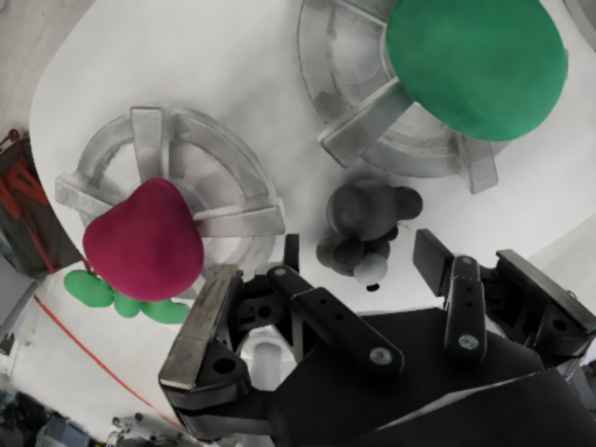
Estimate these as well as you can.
Q: How far is the surface at (279, 155) laterally from where the fingertips are in millimeters?
A: 42 mm left.
Q: On which side, left or right, of the fingers is the surface at (47, 167)?
A: Left.
Q: Do I correct left or right to get aligned with the surface at (392, 182)?
A: Right.
Q: how far is the surface at (279, 155) in front of gripper along the direction its pointing
Give it in millimeters.
A: Roughly 5 mm.
Q: image from the wrist: is it up or down to get on the surface at (279, 155)
A: Up.
